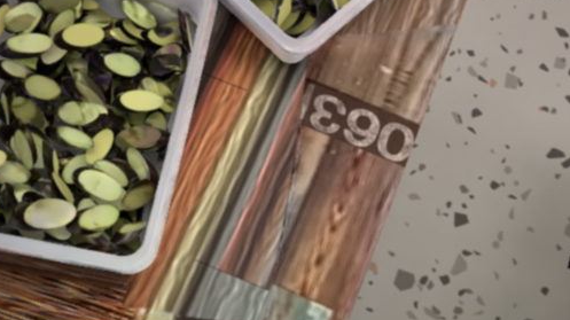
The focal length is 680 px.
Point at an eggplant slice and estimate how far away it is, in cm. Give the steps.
Pixel: (87, 32)
Opposite edges: (53, 36), (104, 36)
Apparent size = 104 - 53 = 51 px
Actual size ~ 5.1 cm
Depth = focal length * actual size / apparent size = 680 * 5.1 / 51 = 68.0 cm
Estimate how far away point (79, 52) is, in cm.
75.6
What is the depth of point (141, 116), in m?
0.724
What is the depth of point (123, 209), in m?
0.656
